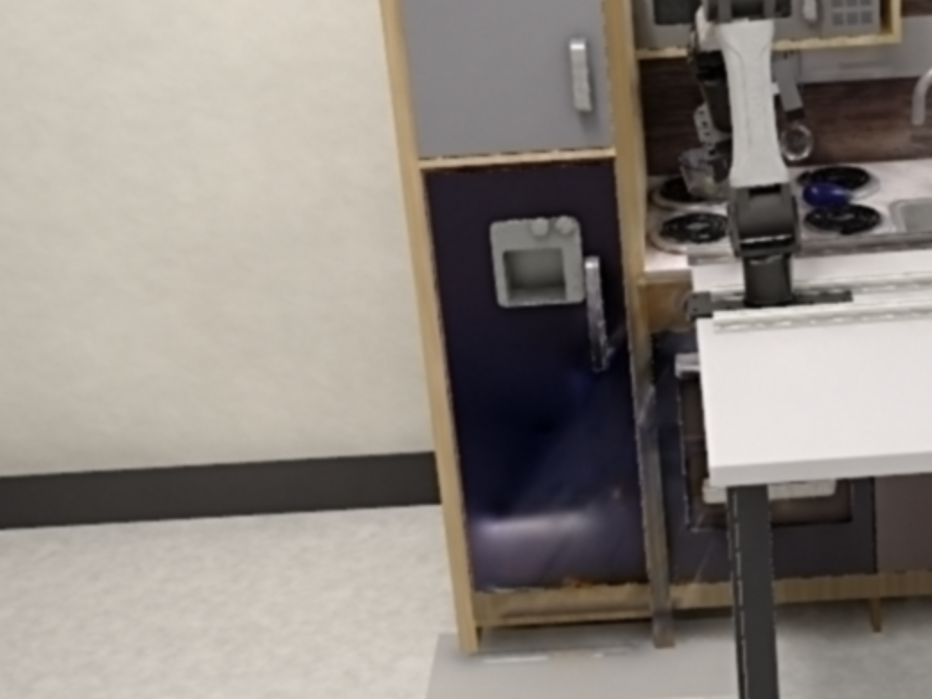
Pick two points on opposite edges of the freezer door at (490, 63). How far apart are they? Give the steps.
Actual size ≈ 25.8 cm
Edge pixels: (408, 68), (606, 56)
Size in pixels = √((606 - 408)² + (68 - 56)²) = 198 px
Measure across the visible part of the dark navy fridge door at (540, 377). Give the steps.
Actual size ≈ 25.0 cm
Edge pixels: (451, 384), (631, 370)
Size in pixels = √((631 - 451)² + (384 - 370)²) = 181 px
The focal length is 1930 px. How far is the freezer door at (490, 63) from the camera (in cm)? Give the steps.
Depth = focal length × actual size / size in pixels = 1930 × 25.8 / 198 = 251.5 cm
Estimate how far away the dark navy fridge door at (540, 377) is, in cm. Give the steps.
Depth = focal length × actual size / size in pixels = 1930 × 25.0 / 181 = 266.6 cm
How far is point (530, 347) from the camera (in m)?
2.631
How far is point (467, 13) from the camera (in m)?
2.459
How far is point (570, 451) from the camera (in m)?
2.690
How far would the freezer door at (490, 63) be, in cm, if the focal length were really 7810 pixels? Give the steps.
Depth = focal length × actual size / size in pixels = 7810 × 25.8 / 198 = 1017.7 cm
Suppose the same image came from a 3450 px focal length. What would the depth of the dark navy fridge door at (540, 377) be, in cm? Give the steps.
Depth = focal length × actual size / size in pixels = 3450 × 25.0 / 181 = 476.5 cm
